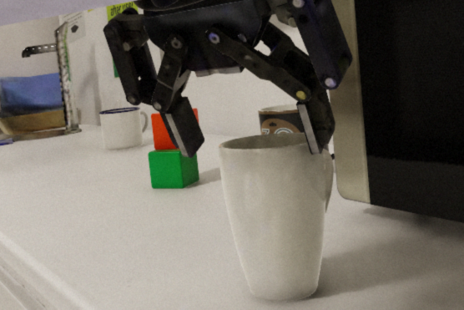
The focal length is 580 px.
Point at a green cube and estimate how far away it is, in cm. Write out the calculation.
Location: (167, 168)
Opposite edges: (149, 170), (198, 167)
Size in pixels = √((198 - 149)² + (170 - 167)²) = 49 px
Actual size ≈ 6.9 cm
Depth = focal length × actual size / size in pixels = 580 × 6.9 / 49 = 81.7 cm
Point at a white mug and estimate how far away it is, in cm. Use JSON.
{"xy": [290, 215], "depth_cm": 36.5}
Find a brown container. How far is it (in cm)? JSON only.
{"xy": [39, 124], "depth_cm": 190.9}
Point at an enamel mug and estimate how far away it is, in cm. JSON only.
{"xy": [113, 133], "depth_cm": 121.8}
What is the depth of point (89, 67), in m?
1.868
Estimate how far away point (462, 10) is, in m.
0.429
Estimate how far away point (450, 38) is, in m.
0.440
